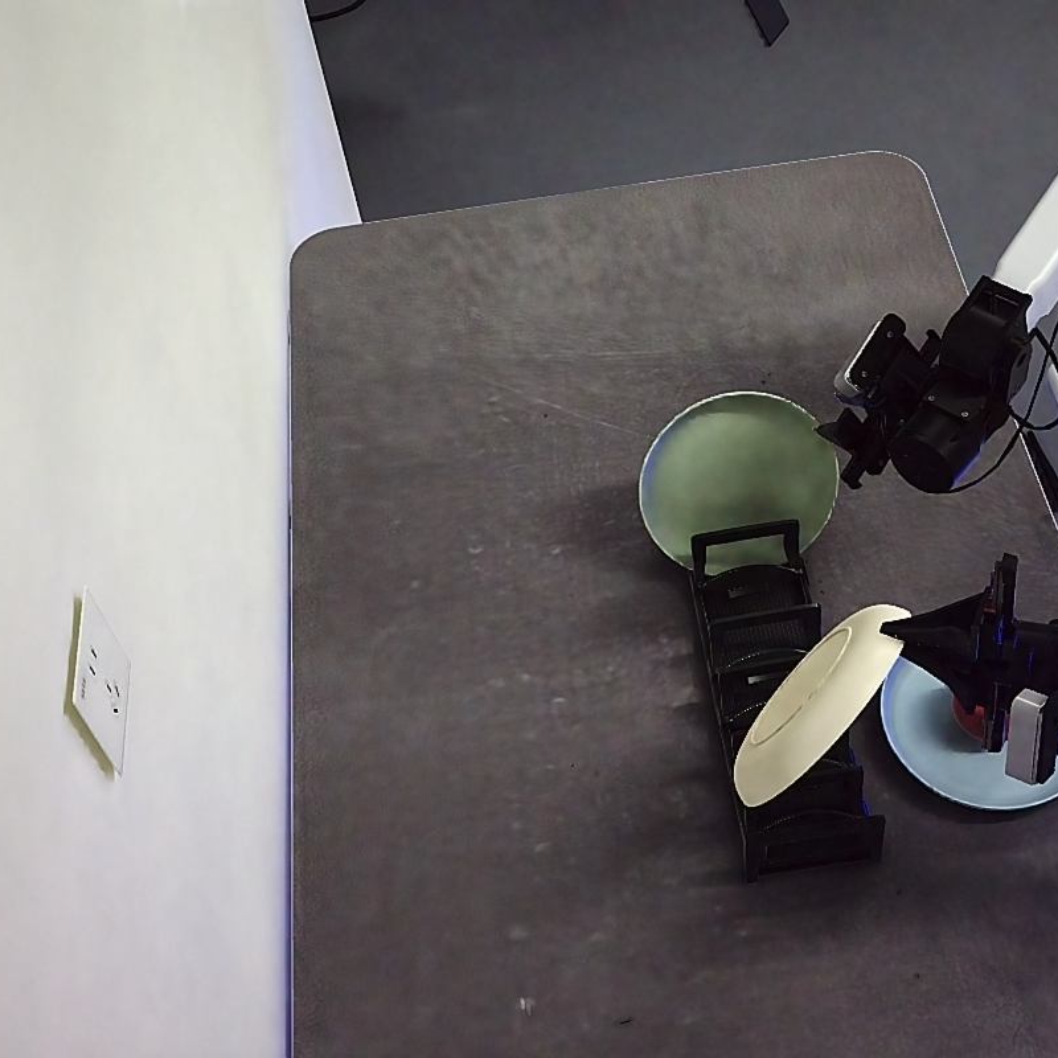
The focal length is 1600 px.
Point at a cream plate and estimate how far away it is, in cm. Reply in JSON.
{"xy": [799, 702], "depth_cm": 121.4}
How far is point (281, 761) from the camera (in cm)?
149.5
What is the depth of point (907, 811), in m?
1.417
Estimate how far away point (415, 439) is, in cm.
173.5
